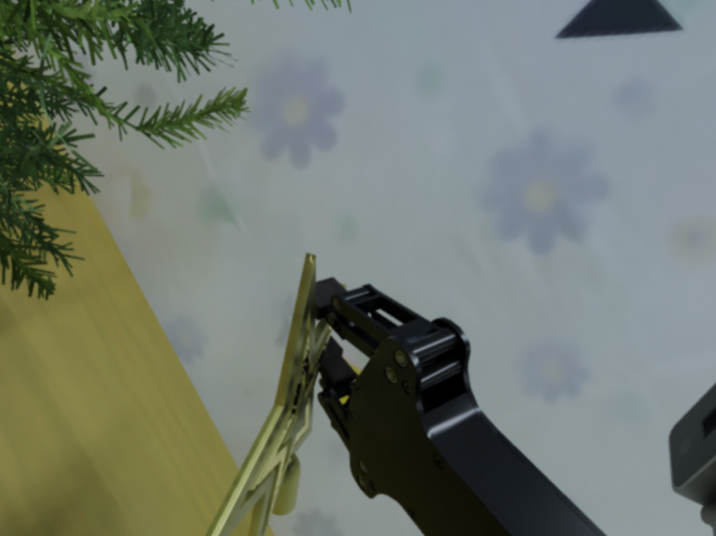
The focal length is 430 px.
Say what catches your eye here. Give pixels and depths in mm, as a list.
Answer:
- gold star ornament (267, 481): 145 mm

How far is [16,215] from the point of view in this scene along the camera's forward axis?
167mm

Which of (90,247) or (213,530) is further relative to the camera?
(90,247)

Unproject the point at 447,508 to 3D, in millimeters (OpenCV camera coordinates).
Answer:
(29, 79, 138)

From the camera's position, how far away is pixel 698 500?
0.608ft

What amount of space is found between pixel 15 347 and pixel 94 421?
95 mm

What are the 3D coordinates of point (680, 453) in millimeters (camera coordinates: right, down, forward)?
(142, 84, 201)

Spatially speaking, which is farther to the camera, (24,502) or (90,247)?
(90,247)

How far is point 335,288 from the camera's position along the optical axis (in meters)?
0.199

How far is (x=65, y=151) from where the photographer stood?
495 mm

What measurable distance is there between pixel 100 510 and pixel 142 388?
12.7 cm

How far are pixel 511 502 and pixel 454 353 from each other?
0.158ft

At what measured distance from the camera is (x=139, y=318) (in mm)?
476

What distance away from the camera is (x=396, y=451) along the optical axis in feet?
0.509

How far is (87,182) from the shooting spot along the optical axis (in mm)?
242

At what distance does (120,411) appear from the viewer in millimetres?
398

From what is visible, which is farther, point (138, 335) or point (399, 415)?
point (138, 335)

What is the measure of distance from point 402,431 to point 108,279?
434mm
